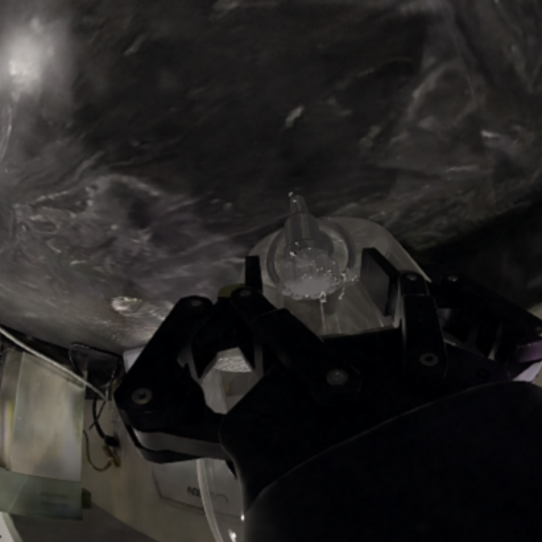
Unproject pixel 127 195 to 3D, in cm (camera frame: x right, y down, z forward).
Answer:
(-11.1, -5.5, 22.2)

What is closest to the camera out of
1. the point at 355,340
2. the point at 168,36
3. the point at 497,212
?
the point at 355,340

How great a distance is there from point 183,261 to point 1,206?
0.19m

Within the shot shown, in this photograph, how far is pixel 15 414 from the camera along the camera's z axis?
0.50 metres

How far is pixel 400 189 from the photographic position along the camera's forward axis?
0.786 ft

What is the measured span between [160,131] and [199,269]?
0.584ft

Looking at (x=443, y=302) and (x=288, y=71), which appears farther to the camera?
(x=288, y=71)

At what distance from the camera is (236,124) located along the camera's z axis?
6.88 inches

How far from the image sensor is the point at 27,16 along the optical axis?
0.09m

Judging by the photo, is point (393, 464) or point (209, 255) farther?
point (209, 255)

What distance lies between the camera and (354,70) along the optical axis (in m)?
0.15

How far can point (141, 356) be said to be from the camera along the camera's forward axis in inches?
3.41

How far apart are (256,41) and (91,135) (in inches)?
4.76

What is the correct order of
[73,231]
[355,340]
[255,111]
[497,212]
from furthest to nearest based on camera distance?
[497,212] → [73,231] → [255,111] → [355,340]

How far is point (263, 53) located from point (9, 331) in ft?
2.54

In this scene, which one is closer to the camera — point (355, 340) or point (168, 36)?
point (355, 340)

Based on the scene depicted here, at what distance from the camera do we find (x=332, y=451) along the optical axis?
43mm

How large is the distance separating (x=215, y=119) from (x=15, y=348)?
730mm

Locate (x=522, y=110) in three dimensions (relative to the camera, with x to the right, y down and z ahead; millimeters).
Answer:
(197, -111, 166)

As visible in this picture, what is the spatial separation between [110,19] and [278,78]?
9.8cm

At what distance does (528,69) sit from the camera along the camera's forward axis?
0.13m

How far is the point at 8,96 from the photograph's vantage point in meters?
0.13

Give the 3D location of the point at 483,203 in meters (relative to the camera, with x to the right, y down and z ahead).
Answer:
(0.217, -0.058, 0.268)
